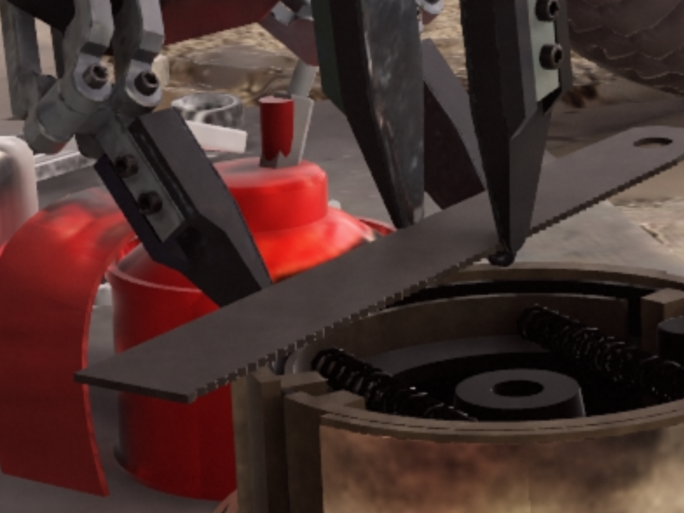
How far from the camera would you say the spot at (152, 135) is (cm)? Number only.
53.5
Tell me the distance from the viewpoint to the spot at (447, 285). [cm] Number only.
59.5
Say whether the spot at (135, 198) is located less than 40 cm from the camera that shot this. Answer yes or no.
No.
